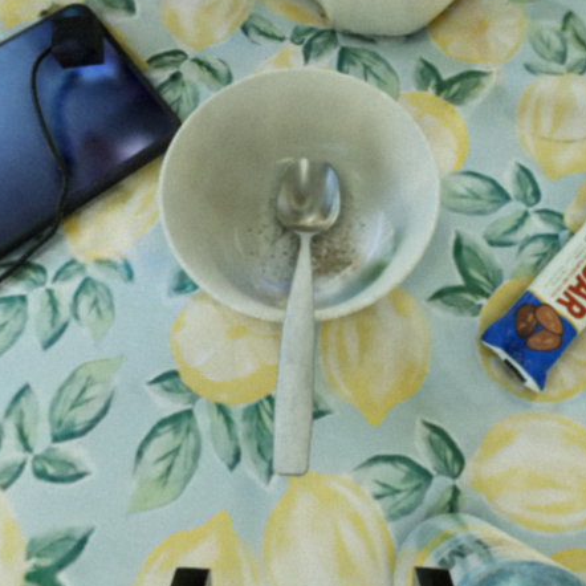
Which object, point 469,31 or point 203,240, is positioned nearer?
point 203,240

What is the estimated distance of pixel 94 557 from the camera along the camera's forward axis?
0.28m

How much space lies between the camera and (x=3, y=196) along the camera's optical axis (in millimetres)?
324

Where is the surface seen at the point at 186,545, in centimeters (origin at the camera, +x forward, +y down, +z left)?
(27.9, 13.2, 5.5)

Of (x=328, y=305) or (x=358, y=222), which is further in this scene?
(x=358, y=222)

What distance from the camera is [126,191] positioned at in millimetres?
333

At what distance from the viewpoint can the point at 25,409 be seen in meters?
0.30

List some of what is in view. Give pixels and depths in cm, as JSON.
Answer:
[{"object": "black charging cable", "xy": [69, 47], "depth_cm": 33.1}, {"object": "snack bar", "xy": [581, 298], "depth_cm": 28.7}, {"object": "silver spoon", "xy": [305, 191], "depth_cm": 31.7}]

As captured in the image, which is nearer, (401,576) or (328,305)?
(401,576)

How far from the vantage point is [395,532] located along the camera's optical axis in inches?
10.87

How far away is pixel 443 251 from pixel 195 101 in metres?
0.20

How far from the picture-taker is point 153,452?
0.956 ft

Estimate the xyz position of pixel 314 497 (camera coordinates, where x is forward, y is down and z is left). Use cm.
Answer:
(28.2, 11.0, -1.3)

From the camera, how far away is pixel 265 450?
0.29 metres

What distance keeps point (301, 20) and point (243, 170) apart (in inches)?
5.47

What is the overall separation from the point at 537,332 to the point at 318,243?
5.43 inches

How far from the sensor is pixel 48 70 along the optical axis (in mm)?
347

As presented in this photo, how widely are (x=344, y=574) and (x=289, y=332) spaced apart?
0.14 m
